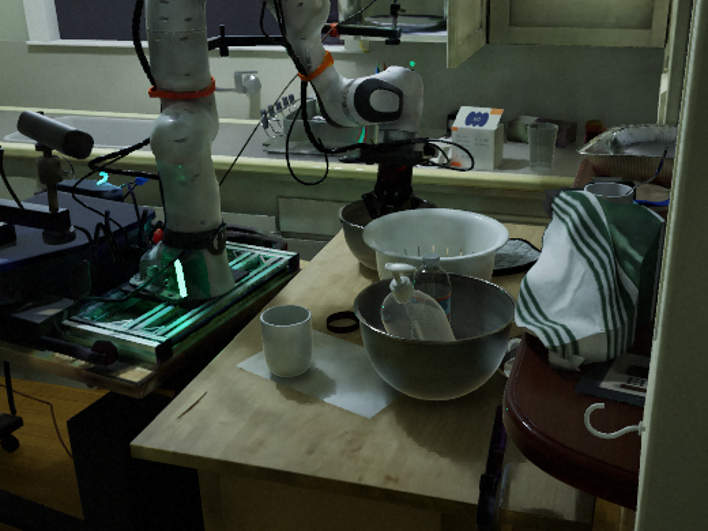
Quick check: how far is point 185,425 from point 136,158?
1: 0.9m
2: 5.2m
3: 1.6m
4: 2.9m
Answer: 3: 1.6m
Measure the straight-line distance from point 577,102 to the green striped towel at 582,268.
1: 3.7m
2: 7.6m
3: 1.8m
Answer: 3: 1.8m
Need depth of point 136,158 from the camera.
1: 15.9m
2: 8.9m
3: 2.8m
4: 4.9m
Answer: 3: 2.8m
Could you figure out which of the cup at 282,332 and the green striped towel at 582,268 is farther away?
1: the green striped towel
2: the cup
Answer: 2: the cup
what is distance of the clear pump bottle at 422,311 to the camera
1: 1.2m
2: 0.7m
Answer: 1: 1.2m
Is point 475,435 nearer to the camera than point 624,44, or the other way round?
1: point 624,44
2: point 475,435
Answer: 2: point 475,435
